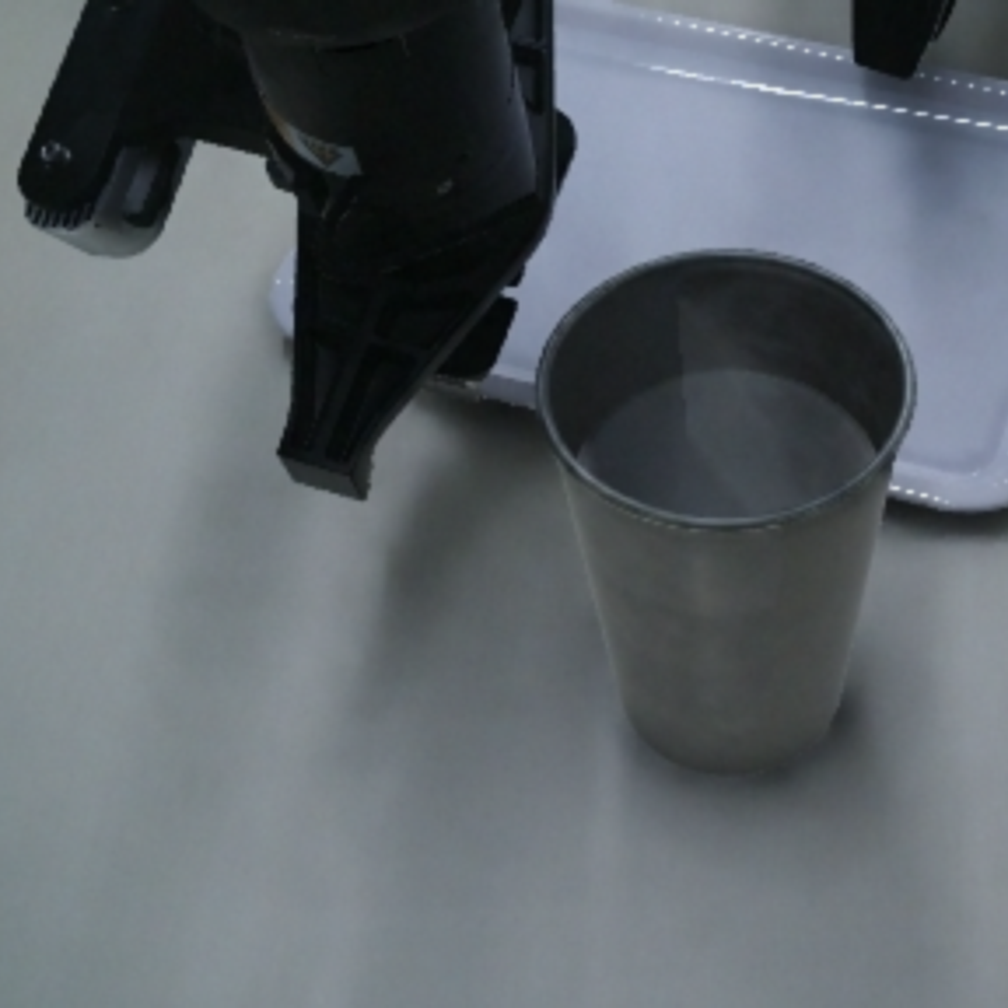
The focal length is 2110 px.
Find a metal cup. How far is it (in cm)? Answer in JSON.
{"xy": [733, 631], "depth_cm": 50.3}
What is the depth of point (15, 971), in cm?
53.4
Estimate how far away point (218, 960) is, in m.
0.535
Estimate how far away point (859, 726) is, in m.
0.578
